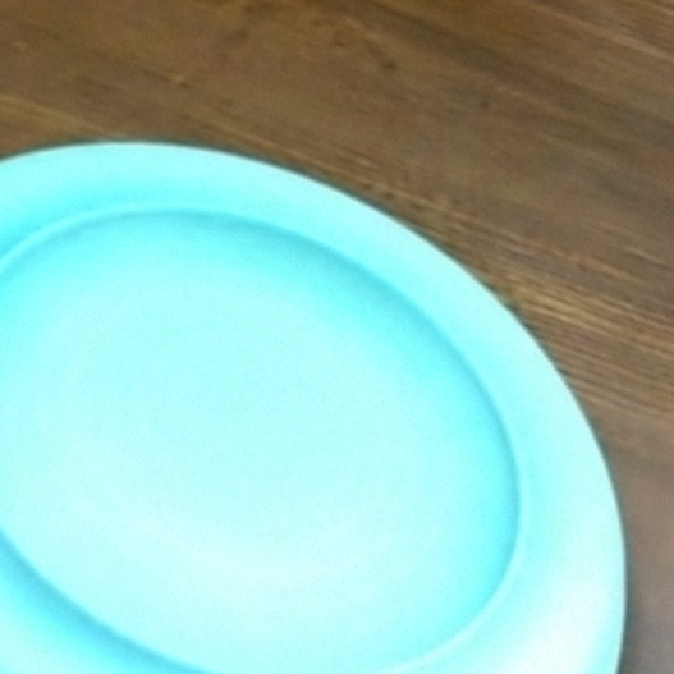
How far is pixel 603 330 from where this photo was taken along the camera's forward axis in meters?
0.484

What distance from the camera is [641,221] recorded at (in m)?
0.520

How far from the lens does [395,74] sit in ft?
1.724

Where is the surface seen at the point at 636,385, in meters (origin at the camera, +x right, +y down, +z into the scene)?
(0.073, 0.012, 0.474)

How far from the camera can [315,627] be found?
14.22 inches

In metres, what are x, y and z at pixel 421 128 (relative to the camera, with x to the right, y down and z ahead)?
(0.023, -0.056, 0.513)

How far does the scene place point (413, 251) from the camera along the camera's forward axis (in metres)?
0.443

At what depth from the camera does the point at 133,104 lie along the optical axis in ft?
1.566

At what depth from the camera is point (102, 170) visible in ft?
1.390

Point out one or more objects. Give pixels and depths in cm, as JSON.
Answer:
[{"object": "plate", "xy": [289, 494], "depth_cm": 38.1}]

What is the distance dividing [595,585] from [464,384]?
5.4 cm

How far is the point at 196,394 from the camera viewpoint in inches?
15.33
